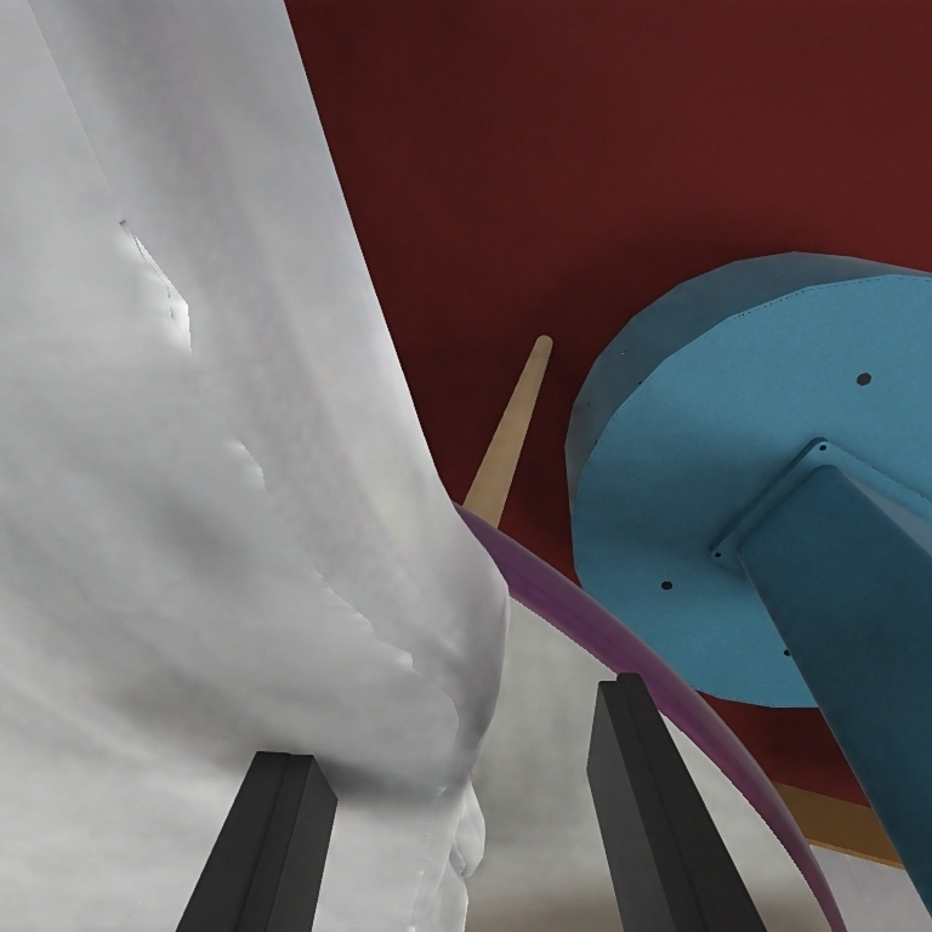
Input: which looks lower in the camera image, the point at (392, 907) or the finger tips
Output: the point at (392, 907)
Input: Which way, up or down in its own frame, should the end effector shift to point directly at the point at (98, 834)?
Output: down
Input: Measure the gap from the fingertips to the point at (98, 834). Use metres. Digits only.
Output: 0.101
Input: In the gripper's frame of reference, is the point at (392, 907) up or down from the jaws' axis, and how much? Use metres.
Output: 0.070 down
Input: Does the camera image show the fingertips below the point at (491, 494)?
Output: yes
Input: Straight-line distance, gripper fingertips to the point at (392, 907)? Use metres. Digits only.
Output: 0.072
